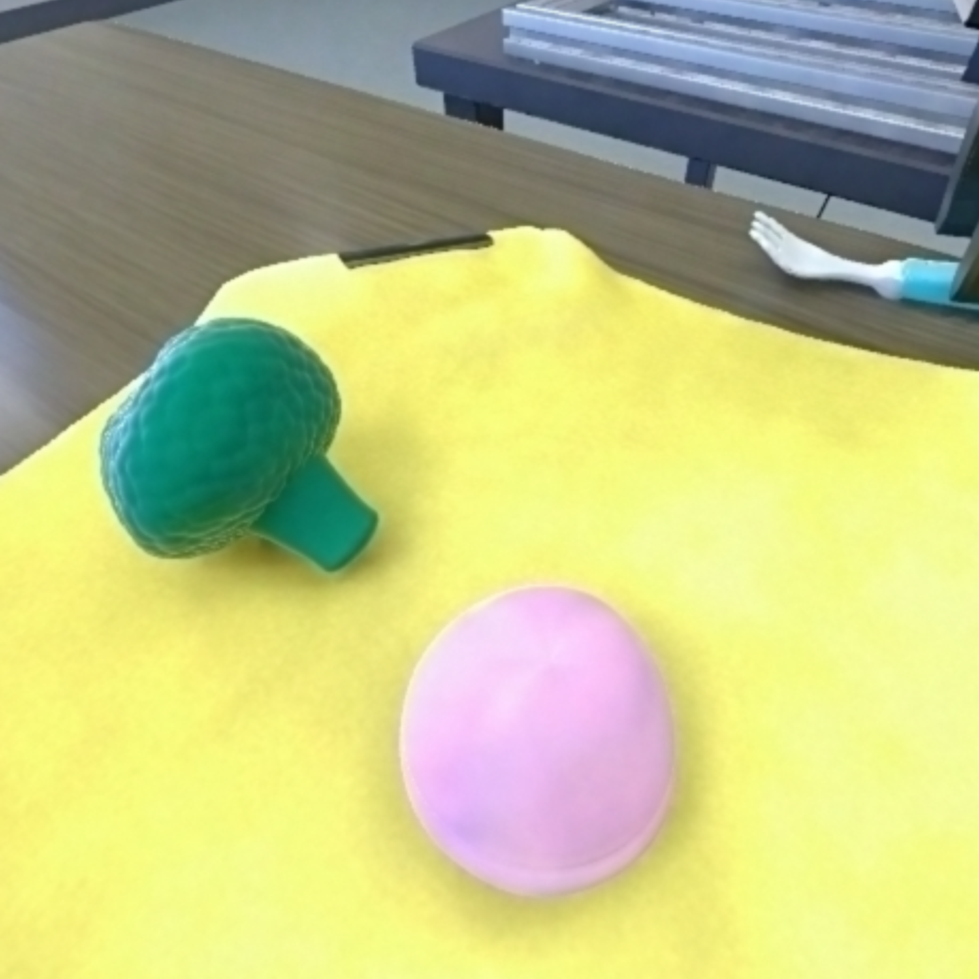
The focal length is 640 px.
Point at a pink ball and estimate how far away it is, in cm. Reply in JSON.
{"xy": [534, 679], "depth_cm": 7.9}
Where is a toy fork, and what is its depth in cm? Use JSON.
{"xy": [775, 239], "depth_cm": 21.0}
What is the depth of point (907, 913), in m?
0.10
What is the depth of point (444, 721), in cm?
8.1
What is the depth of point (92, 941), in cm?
9.6
